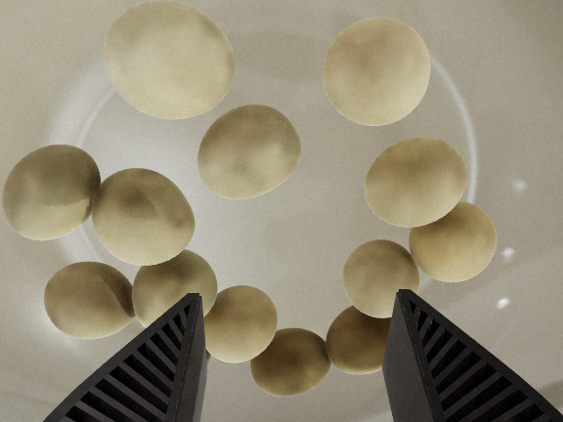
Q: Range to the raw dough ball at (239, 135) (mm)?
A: ~149mm
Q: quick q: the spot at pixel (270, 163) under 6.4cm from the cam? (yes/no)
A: no
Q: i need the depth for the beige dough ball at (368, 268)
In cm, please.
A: ~18.6cm
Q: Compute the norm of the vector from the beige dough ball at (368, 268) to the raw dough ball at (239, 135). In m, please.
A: ~0.070m
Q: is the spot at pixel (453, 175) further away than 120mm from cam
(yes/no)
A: yes
